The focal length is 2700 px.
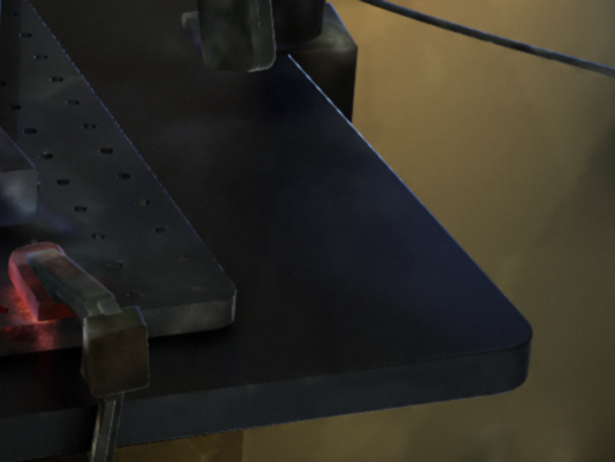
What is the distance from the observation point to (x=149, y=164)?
1.139 metres

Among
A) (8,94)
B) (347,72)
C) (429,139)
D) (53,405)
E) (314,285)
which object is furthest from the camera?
(429,139)

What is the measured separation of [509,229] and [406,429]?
162mm

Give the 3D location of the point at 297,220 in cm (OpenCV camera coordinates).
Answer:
(-0.4, -0.4, 110.3)

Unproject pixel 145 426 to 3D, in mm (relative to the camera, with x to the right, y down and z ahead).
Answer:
(-58, 71, 973)

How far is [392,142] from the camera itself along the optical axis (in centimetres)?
180.2

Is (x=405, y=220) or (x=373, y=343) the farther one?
(x=405, y=220)

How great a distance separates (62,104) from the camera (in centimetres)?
116.0

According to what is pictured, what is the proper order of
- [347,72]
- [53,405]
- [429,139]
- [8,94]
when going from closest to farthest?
1. [53,405]
2. [8,94]
3. [347,72]
4. [429,139]

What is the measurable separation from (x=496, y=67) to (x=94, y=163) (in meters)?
0.748

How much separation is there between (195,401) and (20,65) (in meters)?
0.271

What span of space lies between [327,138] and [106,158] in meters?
0.110

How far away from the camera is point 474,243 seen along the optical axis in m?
1.880

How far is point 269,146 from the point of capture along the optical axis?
1.164 metres

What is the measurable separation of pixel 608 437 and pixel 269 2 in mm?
1498

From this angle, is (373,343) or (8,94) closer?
(373,343)

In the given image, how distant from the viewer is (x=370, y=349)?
1011 millimetres

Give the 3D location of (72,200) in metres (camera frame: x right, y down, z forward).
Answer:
(-0.094, -0.012, 1.079)

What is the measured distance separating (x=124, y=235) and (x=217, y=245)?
43 mm

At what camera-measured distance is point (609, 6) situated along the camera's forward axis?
1852 millimetres

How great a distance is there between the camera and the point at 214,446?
1881mm

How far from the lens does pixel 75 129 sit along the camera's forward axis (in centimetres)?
113.8

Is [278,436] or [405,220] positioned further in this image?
[278,436]
